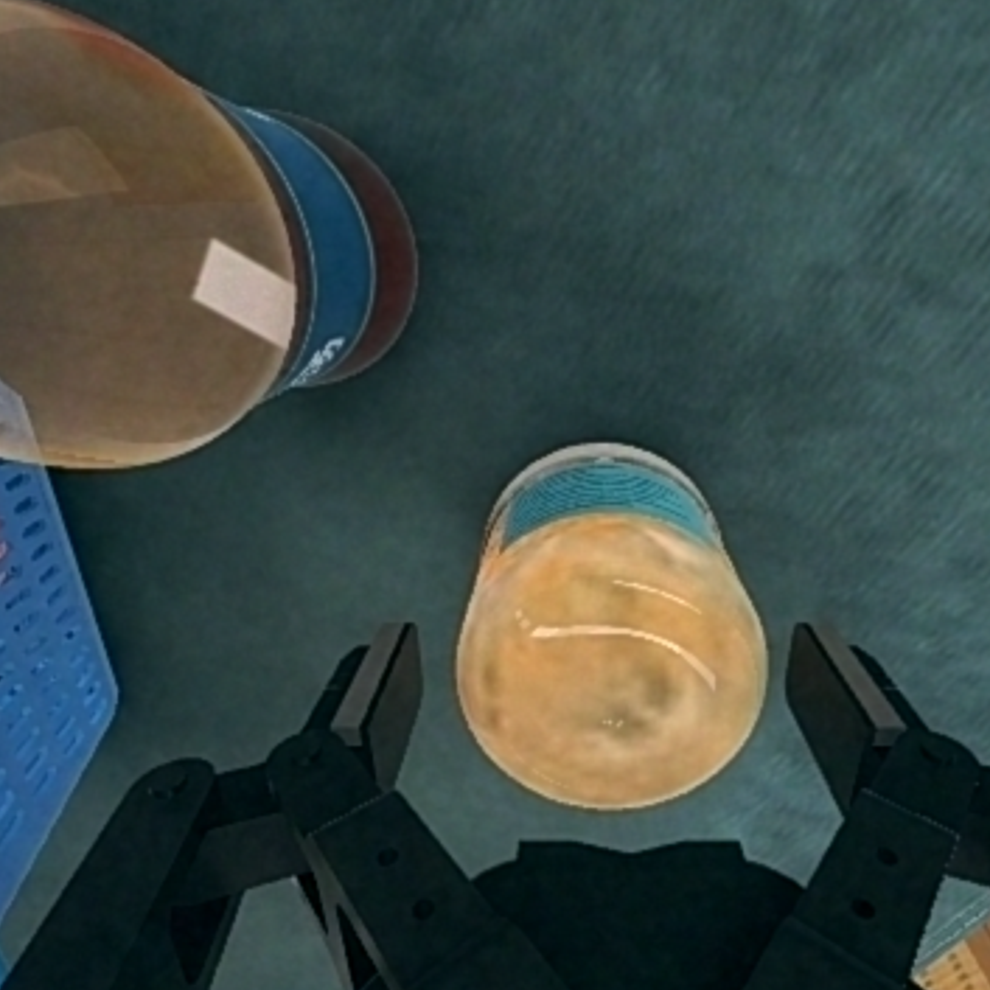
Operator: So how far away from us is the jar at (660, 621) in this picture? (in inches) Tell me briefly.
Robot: Roughly 4.6 inches from the viewpoint.
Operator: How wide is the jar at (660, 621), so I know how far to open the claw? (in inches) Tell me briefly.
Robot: 2.4 inches
